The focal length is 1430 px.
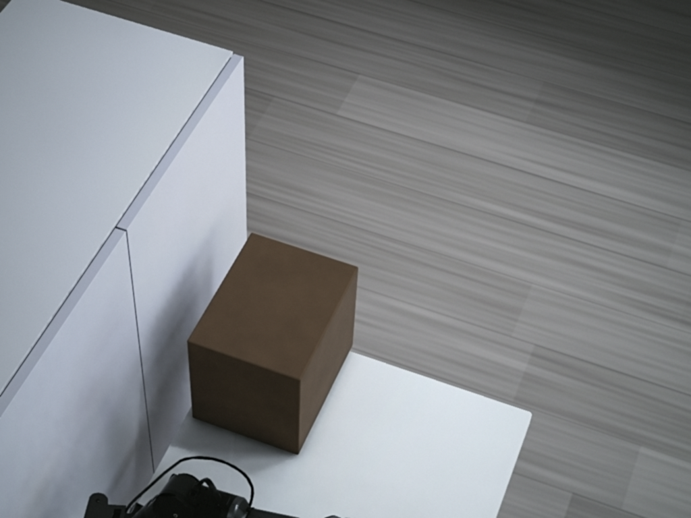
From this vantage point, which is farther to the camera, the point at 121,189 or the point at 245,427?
the point at 245,427

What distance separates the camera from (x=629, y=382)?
350.3 cm

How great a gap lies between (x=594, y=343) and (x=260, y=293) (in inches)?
55.99

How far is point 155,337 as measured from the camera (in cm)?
239.8

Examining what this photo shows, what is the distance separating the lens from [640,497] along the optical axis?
3.289 metres

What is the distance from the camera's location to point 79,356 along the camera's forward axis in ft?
6.885

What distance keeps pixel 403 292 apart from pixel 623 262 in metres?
0.597

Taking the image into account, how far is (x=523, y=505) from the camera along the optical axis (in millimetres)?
3263

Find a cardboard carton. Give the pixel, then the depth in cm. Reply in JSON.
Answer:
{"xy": [256, 357], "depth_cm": 230.1}

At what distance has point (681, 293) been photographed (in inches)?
145.46

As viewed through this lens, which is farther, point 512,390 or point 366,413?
point 512,390

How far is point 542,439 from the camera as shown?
3383 millimetres

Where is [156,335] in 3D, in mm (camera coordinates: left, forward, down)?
(317, 2401, 129)

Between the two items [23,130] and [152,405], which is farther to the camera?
[152,405]

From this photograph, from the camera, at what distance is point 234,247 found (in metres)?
2.671

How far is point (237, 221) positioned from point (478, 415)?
1.863 feet

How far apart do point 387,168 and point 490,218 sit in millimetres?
325

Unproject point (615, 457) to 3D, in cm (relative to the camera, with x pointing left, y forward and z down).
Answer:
(-63.5, 335.8, 46.7)
